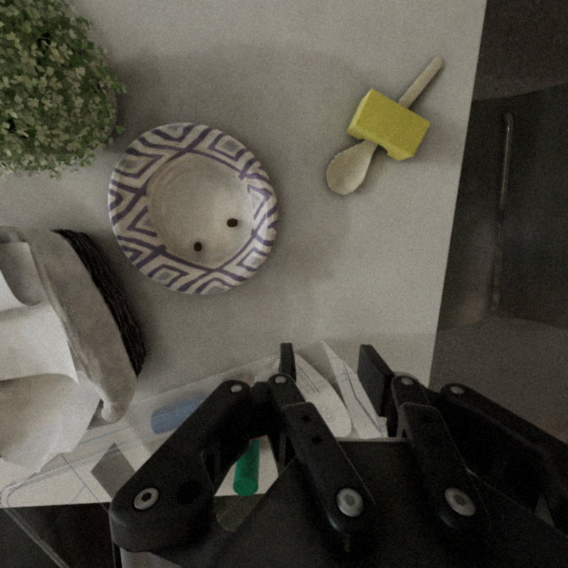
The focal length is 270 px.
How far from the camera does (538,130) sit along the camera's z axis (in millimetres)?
533

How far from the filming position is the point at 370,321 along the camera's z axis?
1.052ft

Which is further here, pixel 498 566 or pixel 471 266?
pixel 471 266

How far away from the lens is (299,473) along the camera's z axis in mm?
75

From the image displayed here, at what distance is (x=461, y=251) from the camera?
24.77 inches

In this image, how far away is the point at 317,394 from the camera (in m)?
0.336

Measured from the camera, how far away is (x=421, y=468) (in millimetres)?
72

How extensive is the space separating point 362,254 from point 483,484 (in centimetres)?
24.1

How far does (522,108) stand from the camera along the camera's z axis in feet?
1.753

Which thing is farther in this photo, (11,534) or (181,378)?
(11,534)

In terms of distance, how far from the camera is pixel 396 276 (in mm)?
306

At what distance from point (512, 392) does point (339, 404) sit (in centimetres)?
139.0

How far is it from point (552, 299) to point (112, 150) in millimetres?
826

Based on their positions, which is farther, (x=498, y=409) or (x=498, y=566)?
(x=498, y=409)

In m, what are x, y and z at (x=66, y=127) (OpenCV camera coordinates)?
(-0.145, -0.104, 0.181)

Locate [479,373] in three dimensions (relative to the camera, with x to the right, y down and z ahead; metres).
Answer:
(0.877, 0.403, 1.219)

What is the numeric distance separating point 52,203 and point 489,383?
160.3 cm
